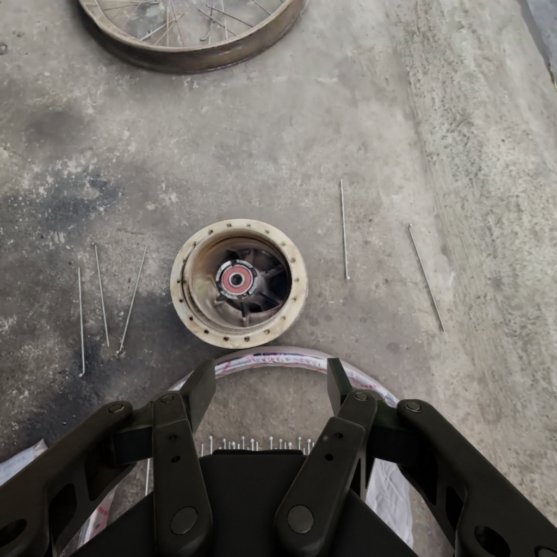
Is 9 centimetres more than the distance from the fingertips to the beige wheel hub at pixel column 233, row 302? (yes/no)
No
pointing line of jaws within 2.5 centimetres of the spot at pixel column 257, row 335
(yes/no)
No
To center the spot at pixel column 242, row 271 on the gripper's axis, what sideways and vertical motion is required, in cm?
Left by 4.3 centimetres; up by 4.5 centimetres
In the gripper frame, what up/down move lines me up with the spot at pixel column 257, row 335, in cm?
Down by 2.8 centimetres
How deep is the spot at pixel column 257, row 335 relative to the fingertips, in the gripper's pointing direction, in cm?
12.7 centimetres
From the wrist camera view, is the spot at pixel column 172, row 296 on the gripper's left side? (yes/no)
Yes
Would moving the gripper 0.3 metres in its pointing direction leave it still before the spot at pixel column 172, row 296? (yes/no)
No
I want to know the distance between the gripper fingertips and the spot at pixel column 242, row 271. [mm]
153 millimetres
